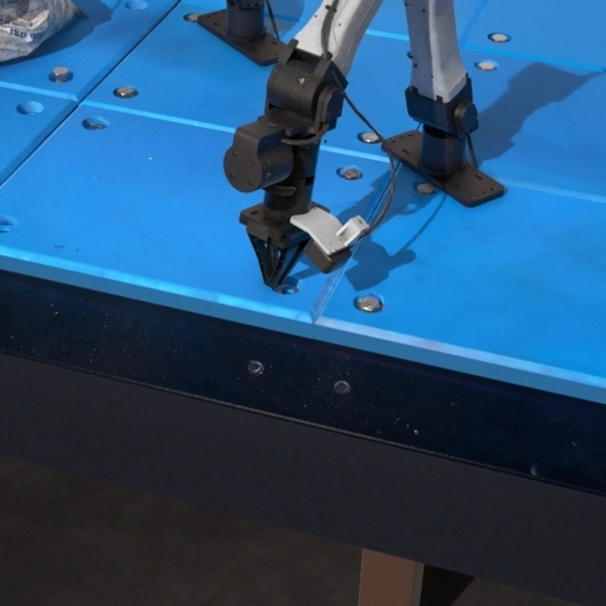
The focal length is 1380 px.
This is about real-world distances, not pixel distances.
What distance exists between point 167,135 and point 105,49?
0.986 ft

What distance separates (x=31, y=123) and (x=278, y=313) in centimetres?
57.8

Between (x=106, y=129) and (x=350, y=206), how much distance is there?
401 millimetres

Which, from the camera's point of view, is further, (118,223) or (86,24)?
(86,24)

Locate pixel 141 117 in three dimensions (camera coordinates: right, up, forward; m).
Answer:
(-0.240, 0.276, 2.057)

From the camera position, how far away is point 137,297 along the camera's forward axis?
173.7cm

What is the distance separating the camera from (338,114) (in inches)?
62.55

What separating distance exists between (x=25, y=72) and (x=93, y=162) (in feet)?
0.991

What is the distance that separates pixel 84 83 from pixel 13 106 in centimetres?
12.4

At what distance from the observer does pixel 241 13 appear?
2221 mm

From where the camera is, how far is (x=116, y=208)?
6.075 feet

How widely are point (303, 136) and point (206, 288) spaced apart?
0.239m

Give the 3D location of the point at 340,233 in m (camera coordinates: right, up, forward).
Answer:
(0.044, 0.081, 1.634)

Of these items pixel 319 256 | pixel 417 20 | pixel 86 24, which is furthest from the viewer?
pixel 86 24

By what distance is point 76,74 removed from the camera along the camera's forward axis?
216.1 centimetres

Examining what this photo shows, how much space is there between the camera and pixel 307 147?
159.5cm

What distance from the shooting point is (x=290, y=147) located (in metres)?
1.586

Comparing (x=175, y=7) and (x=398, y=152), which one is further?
(x=175, y=7)

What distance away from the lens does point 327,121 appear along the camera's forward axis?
1.574 metres

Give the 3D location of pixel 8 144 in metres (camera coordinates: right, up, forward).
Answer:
(-0.421, 0.226, 1.979)

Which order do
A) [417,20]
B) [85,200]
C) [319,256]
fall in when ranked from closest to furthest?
[319,256], [417,20], [85,200]

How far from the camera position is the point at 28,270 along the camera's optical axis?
177.0 centimetres

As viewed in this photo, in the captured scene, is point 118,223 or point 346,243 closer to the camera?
point 346,243
